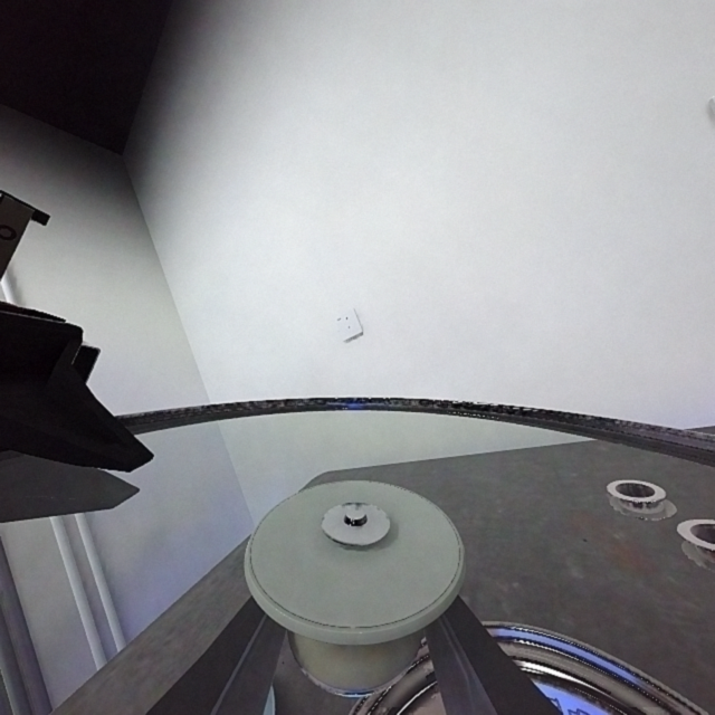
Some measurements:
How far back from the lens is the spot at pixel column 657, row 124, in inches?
16.4 inches
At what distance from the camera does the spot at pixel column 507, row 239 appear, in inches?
21.6 inches
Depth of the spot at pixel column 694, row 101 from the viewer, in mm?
394 millimetres
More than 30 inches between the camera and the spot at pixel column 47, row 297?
yep
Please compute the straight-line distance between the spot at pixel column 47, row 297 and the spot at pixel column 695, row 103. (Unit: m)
1.989 metres
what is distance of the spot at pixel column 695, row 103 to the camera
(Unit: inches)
15.5 inches
